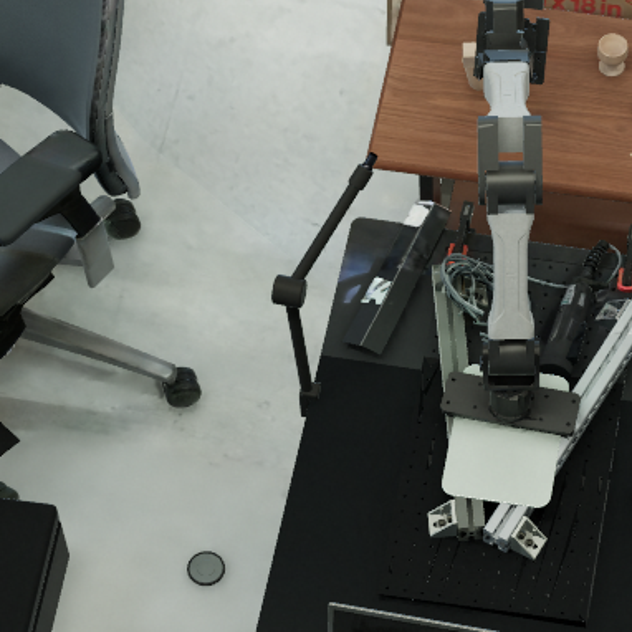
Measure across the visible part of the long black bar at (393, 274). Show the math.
Real size ≈ 6.2 cm
Edge pixels: (380, 268), (415, 285)
Apparent size = √((415 - 380)² + (285 - 268)²) = 39 px
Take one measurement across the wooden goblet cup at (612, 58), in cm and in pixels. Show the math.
Real size ≈ 7.2 cm
Edge pixels: (612, 33), (612, 77)
Apparent size = 77 - 33 = 44 px
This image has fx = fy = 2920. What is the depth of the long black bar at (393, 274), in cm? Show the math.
Distance from the camera = focal length · real size / apparent size = 2920 · 6.2 / 39 = 464.2 cm
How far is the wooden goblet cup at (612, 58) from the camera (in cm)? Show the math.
Distance from the camera = focal length · real size / apparent size = 2920 · 7.2 / 44 = 477.8 cm
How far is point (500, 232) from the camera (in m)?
4.111
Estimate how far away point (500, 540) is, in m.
4.208
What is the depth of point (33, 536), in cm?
487.0
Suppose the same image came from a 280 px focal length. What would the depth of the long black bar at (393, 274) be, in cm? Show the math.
Distance from the camera = focal length · real size / apparent size = 280 · 6.2 / 39 = 44.5 cm
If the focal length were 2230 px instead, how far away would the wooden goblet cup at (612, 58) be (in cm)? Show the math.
Distance from the camera = focal length · real size / apparent size = 2230 · 7.2 / 44 = 364.9 cm
